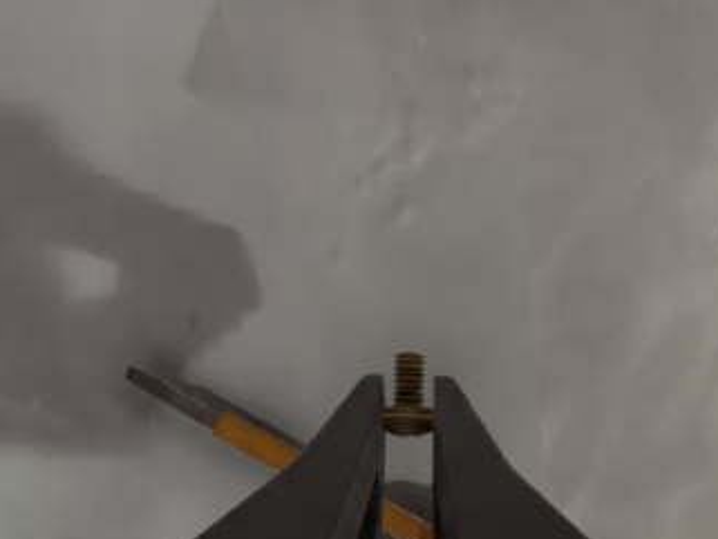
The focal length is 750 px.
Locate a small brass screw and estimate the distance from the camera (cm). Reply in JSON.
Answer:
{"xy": [414, 423], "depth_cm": 11.2}

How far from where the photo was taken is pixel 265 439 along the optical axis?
0.514 feet

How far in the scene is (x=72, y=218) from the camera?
164mm

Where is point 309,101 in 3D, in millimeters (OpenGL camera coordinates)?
(-10, 35, -157)

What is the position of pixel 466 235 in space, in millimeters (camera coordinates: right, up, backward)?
(23, 7, -158)

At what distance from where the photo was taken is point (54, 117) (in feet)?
0.535

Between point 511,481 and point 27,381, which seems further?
point 27,381

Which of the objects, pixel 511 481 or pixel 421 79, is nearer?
pixel 511 481

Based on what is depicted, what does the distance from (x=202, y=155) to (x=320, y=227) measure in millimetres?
29

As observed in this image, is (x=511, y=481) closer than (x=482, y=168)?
Yes

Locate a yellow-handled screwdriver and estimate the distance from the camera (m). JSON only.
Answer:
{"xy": [233, 437], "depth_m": 0.156}

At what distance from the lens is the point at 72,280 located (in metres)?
0.166

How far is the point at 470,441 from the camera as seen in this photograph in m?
0.088

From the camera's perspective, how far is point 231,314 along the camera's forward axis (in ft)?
0.542

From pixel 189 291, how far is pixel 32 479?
5.8 centimetres

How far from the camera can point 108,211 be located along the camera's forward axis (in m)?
0.163

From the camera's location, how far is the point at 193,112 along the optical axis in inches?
6.33

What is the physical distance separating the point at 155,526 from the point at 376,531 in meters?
0.086

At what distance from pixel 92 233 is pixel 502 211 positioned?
3.45 inches
